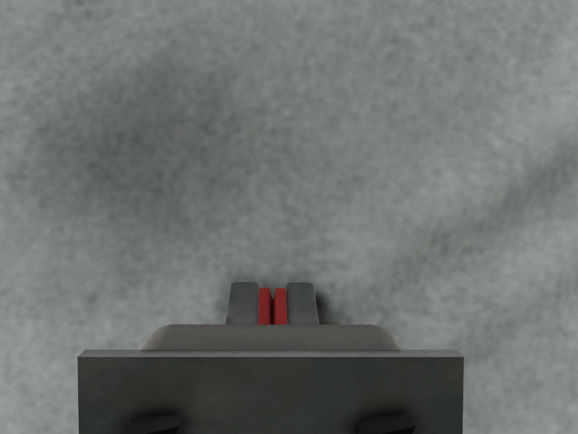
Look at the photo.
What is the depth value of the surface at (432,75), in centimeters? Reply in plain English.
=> The estimated depth of the surface at (432,75) from the camera is 15.6 cm.
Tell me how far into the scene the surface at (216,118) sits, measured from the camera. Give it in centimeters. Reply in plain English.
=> In this image, the depth of the surface at (216,118) is roughly 15.5 cm.
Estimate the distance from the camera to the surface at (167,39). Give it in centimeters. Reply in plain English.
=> The distance between the lens and the surface at (167,39) is 15.6 cm.
